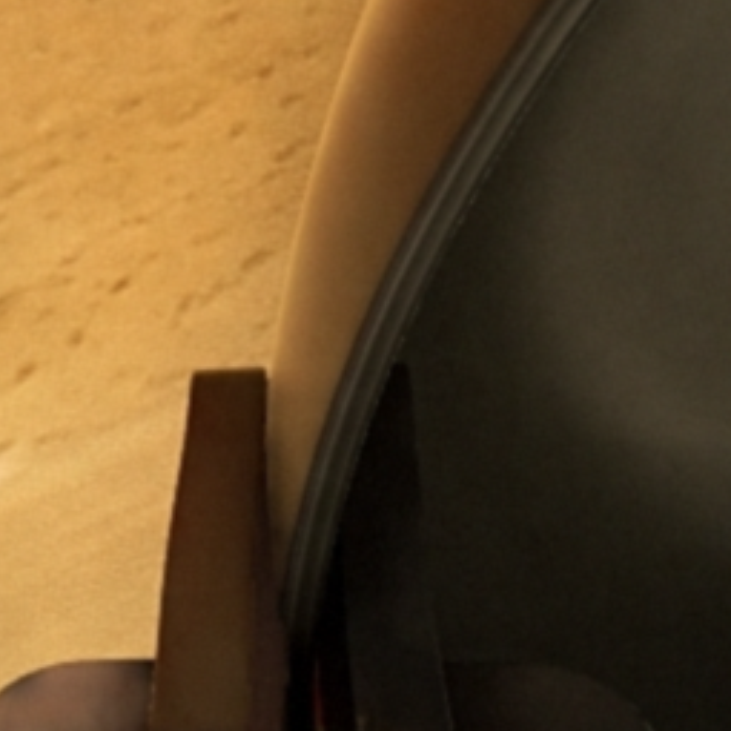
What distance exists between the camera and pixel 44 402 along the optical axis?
191mm

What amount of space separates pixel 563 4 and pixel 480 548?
9.8cm

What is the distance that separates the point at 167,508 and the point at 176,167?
0.176 feet

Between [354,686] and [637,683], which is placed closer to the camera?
[354,686]

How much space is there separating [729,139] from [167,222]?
6.7cm

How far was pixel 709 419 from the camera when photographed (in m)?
0.18

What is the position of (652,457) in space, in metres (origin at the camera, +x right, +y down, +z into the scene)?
(0.033, 0.010, 0.176)

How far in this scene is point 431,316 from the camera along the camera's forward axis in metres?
0.15

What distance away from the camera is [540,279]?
0.16 m

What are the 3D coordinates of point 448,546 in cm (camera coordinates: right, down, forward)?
(0.8, 1.8, 15.4)

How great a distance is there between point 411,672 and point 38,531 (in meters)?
0.13

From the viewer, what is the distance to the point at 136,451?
0.20m

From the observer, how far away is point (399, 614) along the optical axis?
0.09 m

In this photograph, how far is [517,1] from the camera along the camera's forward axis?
0.232ft

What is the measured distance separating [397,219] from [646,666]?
111 mm

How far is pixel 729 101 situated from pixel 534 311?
0.097 ft

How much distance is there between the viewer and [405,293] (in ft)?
0.25

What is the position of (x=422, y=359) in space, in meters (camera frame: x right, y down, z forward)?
(0.006, -0.001, 0.149)

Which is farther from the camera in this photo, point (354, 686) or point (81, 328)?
point (81, 328)

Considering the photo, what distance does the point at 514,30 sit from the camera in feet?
0.23
